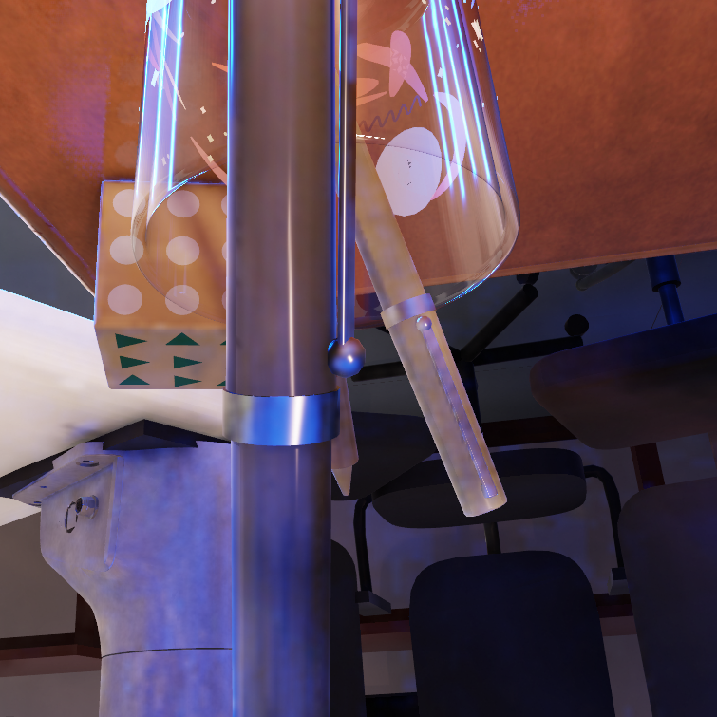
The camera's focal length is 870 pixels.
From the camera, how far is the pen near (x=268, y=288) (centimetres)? Approx. 7.0 centimetres.
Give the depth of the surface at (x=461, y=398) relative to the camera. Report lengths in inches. Approx. 7.7 inches.
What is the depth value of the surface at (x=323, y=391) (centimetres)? Approx. 7.3 centimetres.
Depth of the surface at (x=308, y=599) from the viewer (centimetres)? Approx. 7.4 centimetres.
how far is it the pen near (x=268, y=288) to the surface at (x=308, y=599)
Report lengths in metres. Approx. 0.027 metres.
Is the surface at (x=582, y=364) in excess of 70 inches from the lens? Nope.
